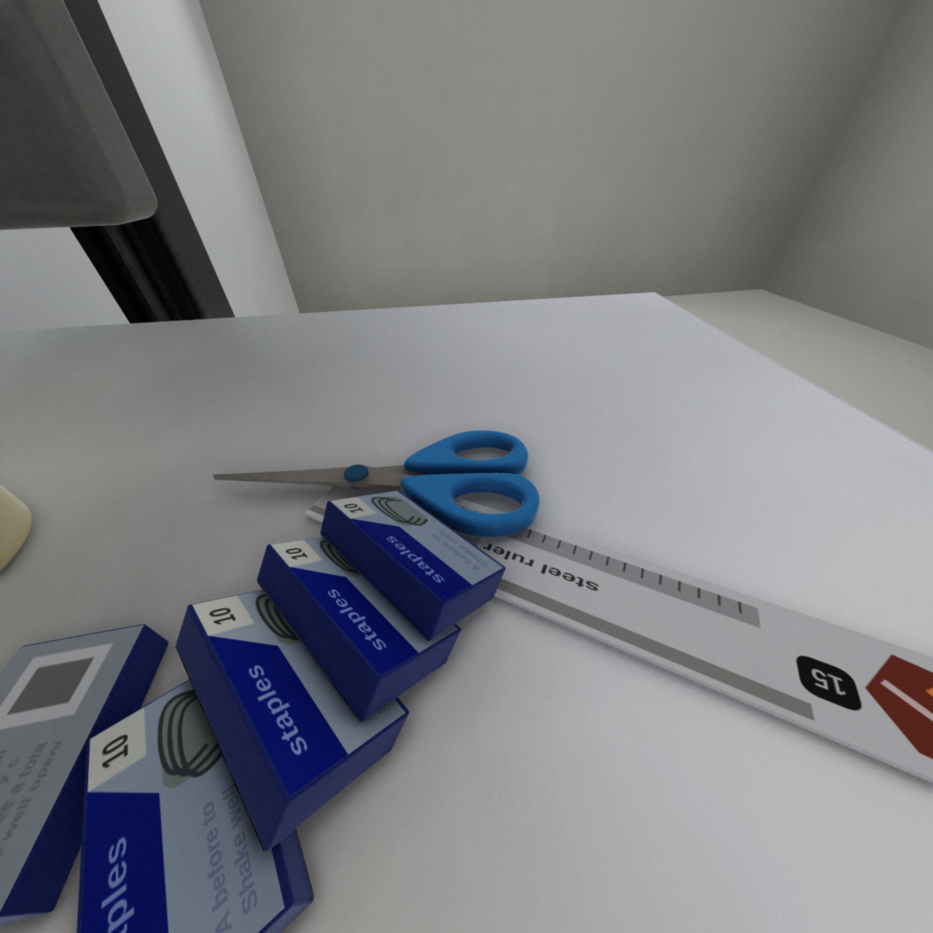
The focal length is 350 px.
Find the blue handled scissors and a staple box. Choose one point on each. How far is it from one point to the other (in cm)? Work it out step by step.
Blue handled scissors: at (434, 467), depth ≈ 14.7 cm
Staple box: at (369, 643), depth ≈ 7.9 cm
Offset in the image plane ≈ 4.0 cm
Depth offset = 14.7 - 7.9 = 6.8 cm
Straight-line distance = √(offset in the image plane² + depth offset²) = √(4.0² + 6.8²) = 7.9 cm
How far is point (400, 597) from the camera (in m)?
0.091
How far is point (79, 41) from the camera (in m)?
0.312
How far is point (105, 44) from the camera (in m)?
0.389
